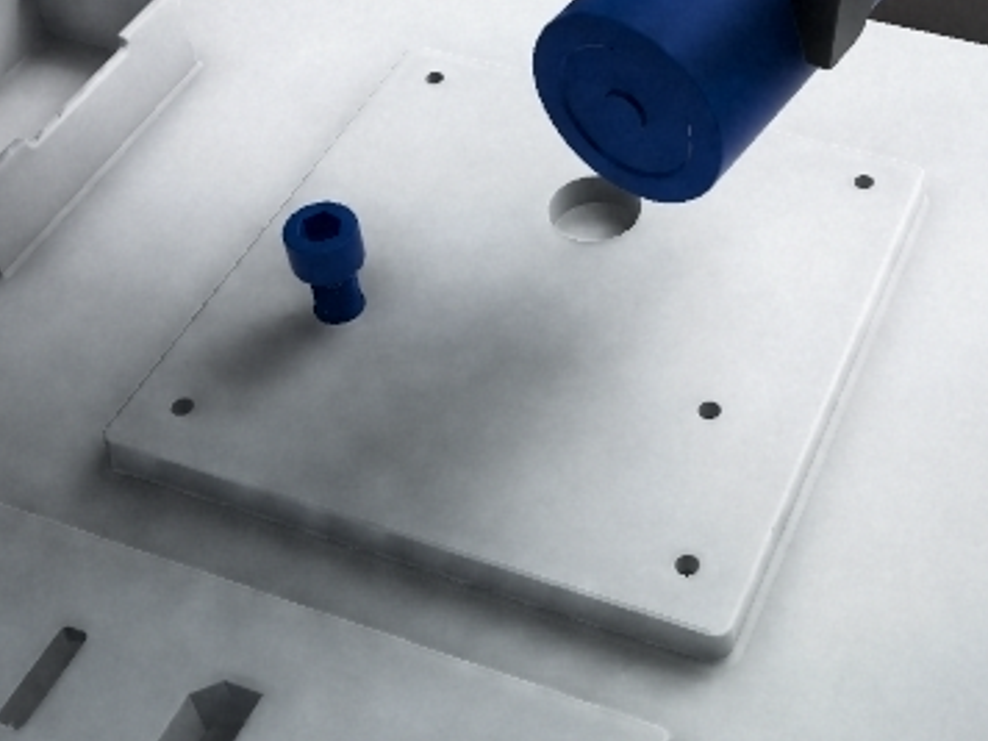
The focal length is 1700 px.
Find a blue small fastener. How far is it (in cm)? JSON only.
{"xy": [320, 256], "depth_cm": 28.1}
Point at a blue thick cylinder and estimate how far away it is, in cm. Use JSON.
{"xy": [717, 48], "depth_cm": 23.5}
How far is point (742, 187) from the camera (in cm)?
31.8
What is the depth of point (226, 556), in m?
0.271
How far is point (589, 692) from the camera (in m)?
0.253
